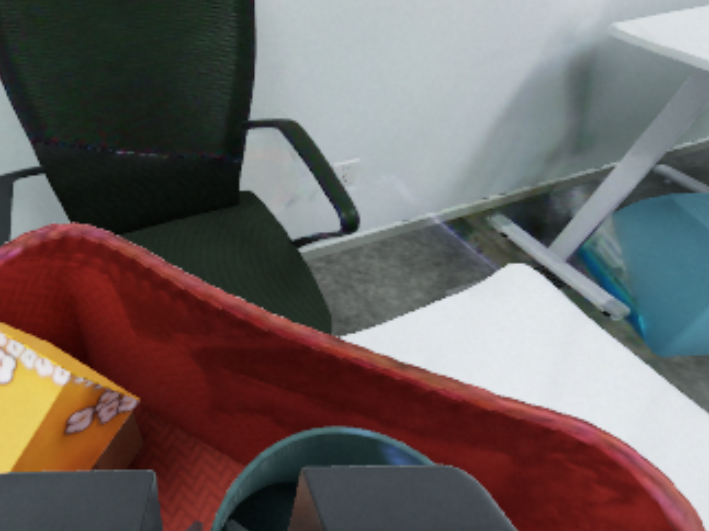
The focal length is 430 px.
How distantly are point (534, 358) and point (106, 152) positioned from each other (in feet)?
2.337

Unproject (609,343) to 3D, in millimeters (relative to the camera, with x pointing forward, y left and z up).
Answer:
(521, -224, -83)

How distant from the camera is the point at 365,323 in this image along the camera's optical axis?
4.648ft

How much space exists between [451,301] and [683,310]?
1.301 meters

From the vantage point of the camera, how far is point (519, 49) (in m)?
1.445

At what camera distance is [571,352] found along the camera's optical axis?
50.0 centimetres

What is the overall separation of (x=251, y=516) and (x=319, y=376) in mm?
81

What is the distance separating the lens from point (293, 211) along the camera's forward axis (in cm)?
135.2

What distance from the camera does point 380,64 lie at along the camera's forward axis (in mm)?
1176

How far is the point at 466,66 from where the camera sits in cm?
136.7

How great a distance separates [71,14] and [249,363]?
703 millimetres

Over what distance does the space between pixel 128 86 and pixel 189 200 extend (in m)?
0.274

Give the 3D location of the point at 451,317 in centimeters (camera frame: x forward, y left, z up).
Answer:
(49.4, -8.0, -5.8)

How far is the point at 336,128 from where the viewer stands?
48.42 inches

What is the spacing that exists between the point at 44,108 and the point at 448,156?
50.18 inches

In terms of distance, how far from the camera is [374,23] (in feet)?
3.552

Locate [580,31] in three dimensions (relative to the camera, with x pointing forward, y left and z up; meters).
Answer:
(1.549, -0.564, 0.657)

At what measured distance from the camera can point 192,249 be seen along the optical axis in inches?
34.04
